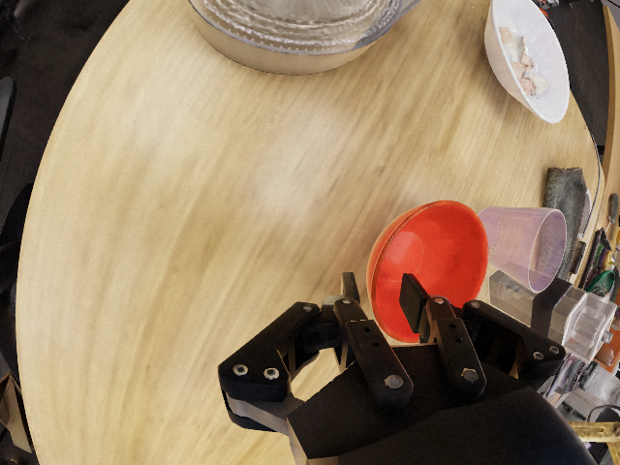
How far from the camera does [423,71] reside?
0.652 ft

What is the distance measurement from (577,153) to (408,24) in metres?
0.371

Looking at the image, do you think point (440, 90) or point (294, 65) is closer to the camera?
point (294, 65)

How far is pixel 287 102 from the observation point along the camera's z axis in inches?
7.12

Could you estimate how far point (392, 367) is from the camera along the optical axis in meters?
0.074

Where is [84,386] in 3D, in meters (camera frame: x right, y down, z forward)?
(-0.231, 0.158, 0.184)

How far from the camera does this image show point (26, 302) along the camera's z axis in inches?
6.08

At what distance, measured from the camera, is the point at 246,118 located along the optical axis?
6.97 inches

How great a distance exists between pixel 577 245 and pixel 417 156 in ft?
1.331

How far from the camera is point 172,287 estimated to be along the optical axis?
18.9cm

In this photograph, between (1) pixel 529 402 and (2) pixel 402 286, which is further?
(2) pixel 402 286

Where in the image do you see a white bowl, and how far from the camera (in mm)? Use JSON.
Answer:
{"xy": [547, 69], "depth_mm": 205}

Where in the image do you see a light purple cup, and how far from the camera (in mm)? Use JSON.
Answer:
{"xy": [524, 251], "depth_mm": 171}

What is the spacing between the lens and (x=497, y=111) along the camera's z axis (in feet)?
0.744

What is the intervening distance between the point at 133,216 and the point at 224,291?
0.292ft

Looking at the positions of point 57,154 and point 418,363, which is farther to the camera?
point 57,154

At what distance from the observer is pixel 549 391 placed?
0.565 m

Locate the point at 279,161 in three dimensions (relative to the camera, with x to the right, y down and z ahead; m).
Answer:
(-0.022, -0.050, 0.189)

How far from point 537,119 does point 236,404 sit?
408mm
